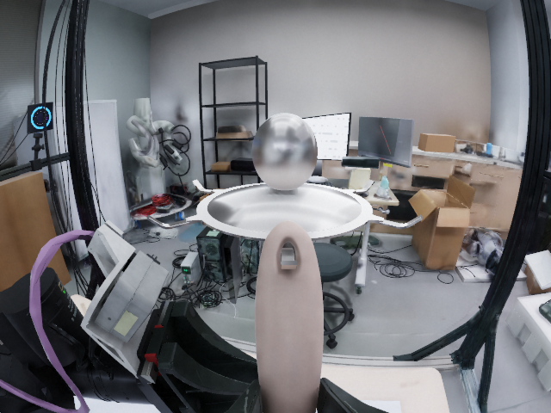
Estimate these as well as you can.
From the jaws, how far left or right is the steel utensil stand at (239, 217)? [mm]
20 mm left.
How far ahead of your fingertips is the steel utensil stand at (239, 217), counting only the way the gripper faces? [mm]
Approx. 40 mm.
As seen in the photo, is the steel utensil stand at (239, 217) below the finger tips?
No.
